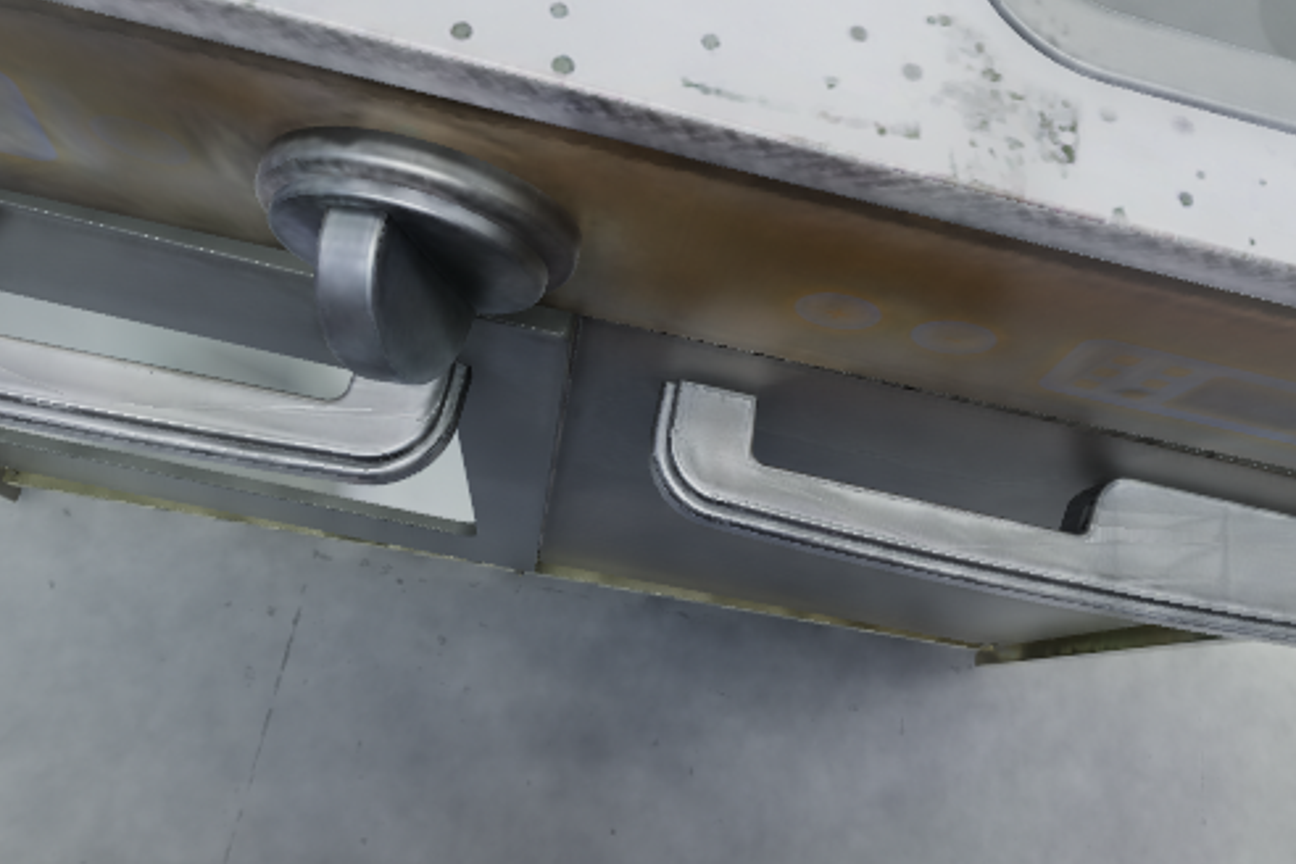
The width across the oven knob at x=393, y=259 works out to 30 mm.
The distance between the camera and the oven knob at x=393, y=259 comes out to 175 mm.
